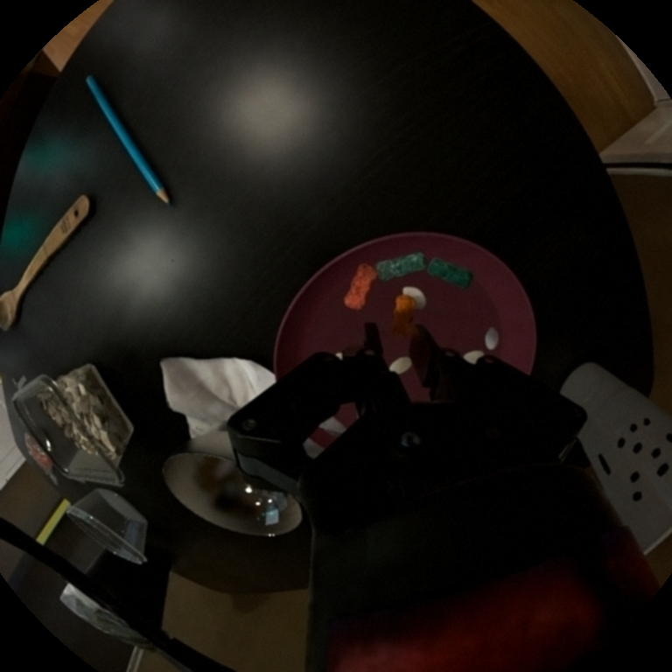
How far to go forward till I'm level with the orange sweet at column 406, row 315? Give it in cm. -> Roughly 1cm ahead of the tips.
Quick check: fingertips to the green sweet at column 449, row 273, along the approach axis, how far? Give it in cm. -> Approximately 1cm.
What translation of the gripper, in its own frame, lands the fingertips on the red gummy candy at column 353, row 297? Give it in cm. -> Shift 2cm left, 2cm up and 1cm forward.
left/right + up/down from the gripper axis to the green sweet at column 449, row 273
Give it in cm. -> It's 4cm right and 4cm up.
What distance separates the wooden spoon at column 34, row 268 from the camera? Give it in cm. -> Depth: 17cm.
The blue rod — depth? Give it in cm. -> Depth: 14cm.
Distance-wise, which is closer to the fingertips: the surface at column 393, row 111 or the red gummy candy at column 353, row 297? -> The red gummy candy at column 353, row 297 — that one's closer.
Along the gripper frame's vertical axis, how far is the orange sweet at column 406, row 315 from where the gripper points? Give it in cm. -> The orange sweet at column 406, row 315 is 1cm up.
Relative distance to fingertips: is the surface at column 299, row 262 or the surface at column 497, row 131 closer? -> It would be the surface at column 299, row 262.
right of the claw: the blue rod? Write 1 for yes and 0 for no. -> 0
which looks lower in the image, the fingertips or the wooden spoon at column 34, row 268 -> The fingertips are lower in the image.
